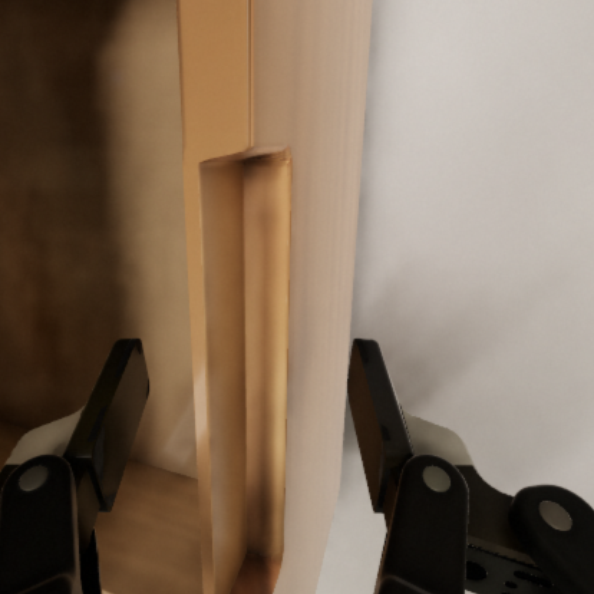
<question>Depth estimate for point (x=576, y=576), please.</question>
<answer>Close to 2.7 inches.</answer>
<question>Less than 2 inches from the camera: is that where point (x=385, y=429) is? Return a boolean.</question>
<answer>false</answer>
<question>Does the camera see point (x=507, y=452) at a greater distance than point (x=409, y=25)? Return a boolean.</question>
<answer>true</answer>
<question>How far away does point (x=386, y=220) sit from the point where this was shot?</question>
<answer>Roughly 9.0 inches.</answer>
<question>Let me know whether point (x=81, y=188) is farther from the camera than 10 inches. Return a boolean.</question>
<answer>false</answer>
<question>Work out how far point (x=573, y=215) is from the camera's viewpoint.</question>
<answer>Somewhere near 8.1 inches.</answer>
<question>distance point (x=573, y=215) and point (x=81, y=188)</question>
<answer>Roughly 9.8 inches in a straight line.</answer>
